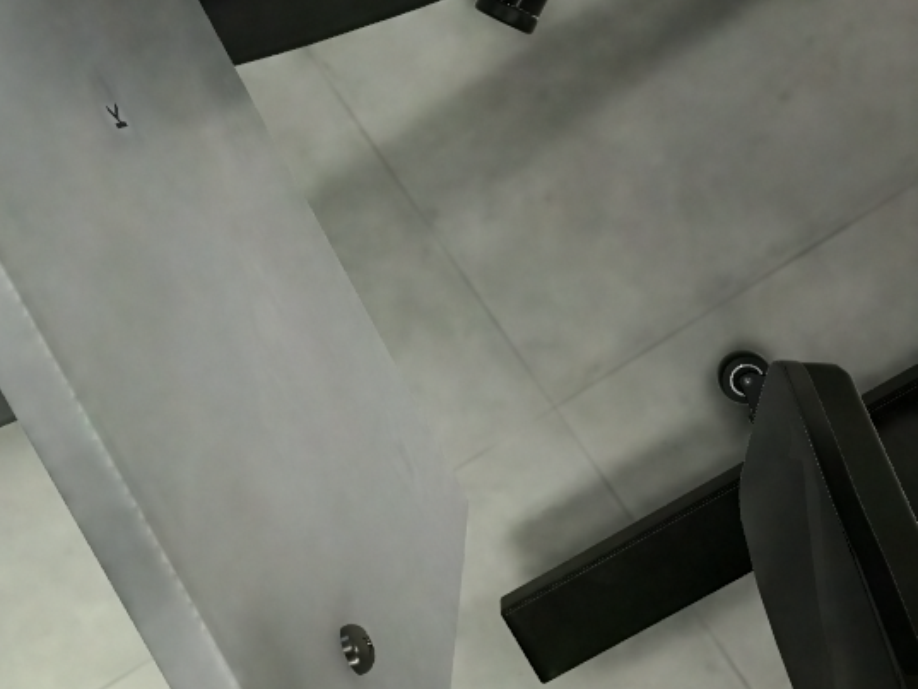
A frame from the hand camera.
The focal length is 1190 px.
Point [94, 534], left of the hand or right of it?
[A] left
[B] right
Answer: [A]
Does point [2, 236] lie left or right of the jaws?
[A] right
[B] left
Answer: [B]
Robot self-check: advance 0.06 m in gripper direction; still short of point [2, 236]?
[A] Yes
[B] No
Answer: [B]
How far in the gripper's pointing direction does point [94, 534] lie beyond the fingertips?
Answer: 0.009 m
